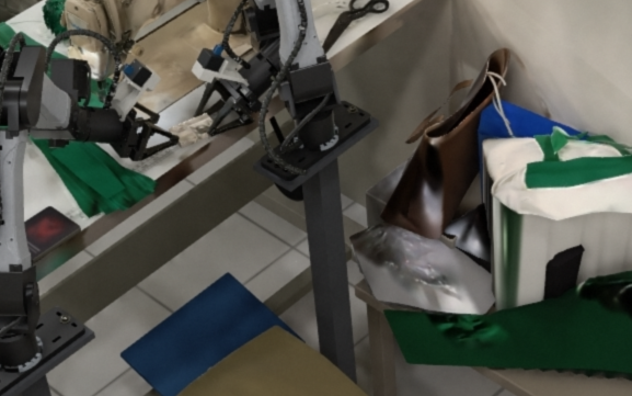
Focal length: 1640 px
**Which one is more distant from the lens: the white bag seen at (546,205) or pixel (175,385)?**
Pixel (175,385).

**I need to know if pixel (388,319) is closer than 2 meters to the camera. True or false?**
False.

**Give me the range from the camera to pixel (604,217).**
2.8 meters.

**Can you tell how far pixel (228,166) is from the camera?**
3.3 meters.

